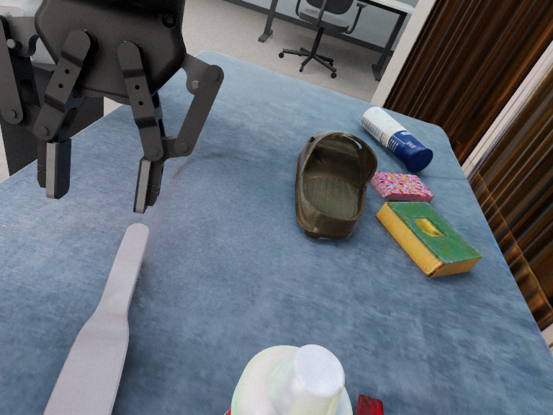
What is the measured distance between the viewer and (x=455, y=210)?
0.64m

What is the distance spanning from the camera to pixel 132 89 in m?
0.21

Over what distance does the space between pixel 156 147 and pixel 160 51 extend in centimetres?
5.6

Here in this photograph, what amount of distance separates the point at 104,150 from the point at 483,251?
1.862ft

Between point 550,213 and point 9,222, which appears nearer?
point 9,222

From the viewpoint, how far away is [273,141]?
0.65m

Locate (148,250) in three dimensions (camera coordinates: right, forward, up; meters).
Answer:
(-0.134, 0.371, -0.045)

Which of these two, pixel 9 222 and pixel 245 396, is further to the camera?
pixel 9 222

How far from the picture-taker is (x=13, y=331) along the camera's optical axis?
0.27 m

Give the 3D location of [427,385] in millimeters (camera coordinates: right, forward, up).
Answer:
(140, 349, -166)

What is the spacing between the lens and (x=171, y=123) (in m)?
0.59

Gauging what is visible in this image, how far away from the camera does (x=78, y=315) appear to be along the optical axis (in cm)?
29.4

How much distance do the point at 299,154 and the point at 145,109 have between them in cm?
43.2

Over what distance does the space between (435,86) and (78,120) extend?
1041 millimetres

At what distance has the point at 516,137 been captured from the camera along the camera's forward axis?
0.86 meters

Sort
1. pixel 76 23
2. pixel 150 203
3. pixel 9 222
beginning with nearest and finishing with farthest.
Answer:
1. pixel 76 23
2. pixel 150 203
3. pixel 9 222

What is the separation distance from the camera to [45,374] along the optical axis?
253 mm

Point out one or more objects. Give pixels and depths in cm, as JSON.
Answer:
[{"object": "pale pink brush", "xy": [86, 390], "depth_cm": 22.7}, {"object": "pink patterned sponge", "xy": [390, 181], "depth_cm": 62.6}, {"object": "dark brown sandal", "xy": [325, 156], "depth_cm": 61.6}, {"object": "blue white canister", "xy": [399, 137], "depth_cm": 71.8}]
